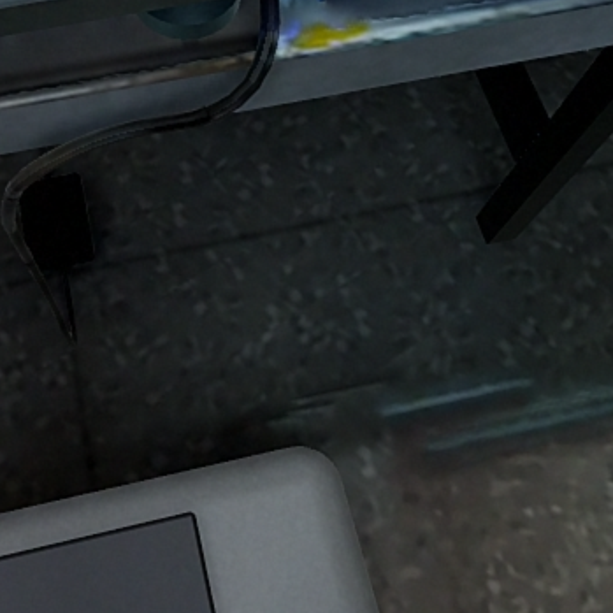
Need the camera-distance difference: point (11,302) minus point (181,575). Report lengths in m. Format: JSON

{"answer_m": 0.247}

Need the camera-distance difference: point (218,139) minus point (334,555). Report lengths in m. Format: JSON

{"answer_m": 0.319}

Now find how far point (334,555) is from point (218,139). Report lengths in m. Format: JSON

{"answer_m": 0.548}

Could you check if point (290,134) is closer to the camera than 1.8 m? Format: JSON

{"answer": true}

the depth at point (562,534) (m)? Format: JSON

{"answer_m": 0.970}

Depth to point (148,153), please. Report lengths in m. Format: JSON

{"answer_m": 1.044}

